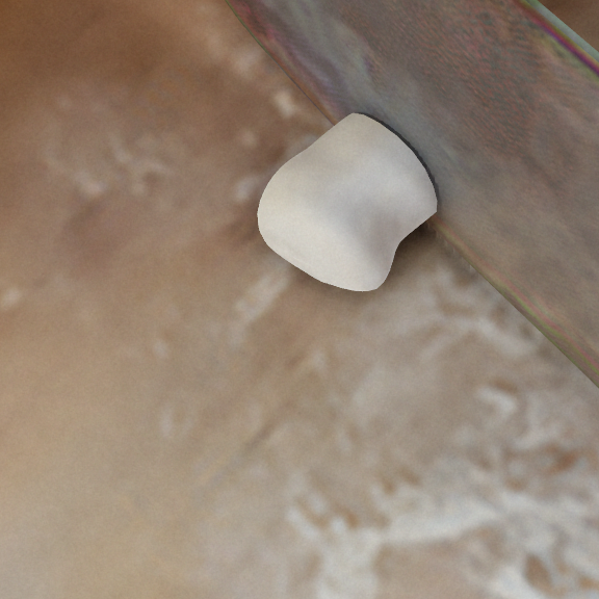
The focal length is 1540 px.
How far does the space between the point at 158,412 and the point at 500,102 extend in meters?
0.10

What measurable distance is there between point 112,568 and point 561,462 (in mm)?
89

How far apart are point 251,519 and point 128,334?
0.151 ft

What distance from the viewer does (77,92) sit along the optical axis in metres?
0.33

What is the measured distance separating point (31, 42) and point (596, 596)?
0.548ft

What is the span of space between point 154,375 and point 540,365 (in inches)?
3.02

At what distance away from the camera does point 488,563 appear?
291 millimetres

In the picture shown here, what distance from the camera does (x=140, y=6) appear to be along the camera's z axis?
0.34 meters

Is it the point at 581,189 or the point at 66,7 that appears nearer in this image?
the point at 581,189

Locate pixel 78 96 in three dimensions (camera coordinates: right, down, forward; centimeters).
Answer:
(-4.8, -4.4, 33.2)

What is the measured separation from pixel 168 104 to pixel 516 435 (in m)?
0.10

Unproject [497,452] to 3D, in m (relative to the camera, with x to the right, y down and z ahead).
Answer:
(0.039, 0.030, 0.300)

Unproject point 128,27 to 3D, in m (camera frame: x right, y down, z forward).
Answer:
(-0.037, -0.060, 0.338)

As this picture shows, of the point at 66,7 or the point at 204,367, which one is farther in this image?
the point at 66,7

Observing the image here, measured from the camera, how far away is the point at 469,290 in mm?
313

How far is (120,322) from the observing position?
12.26 inches

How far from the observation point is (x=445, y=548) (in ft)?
0.96

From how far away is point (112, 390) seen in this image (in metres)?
0.31

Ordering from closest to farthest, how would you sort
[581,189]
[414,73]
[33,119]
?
1. [581,189]
2. [414,73]
3. [33,119]

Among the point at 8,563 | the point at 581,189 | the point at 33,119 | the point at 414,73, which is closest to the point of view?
the point at 581,189

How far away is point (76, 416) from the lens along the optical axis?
0.996 ft

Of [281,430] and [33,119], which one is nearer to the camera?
[281,430]

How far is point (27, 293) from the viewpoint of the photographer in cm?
31.4
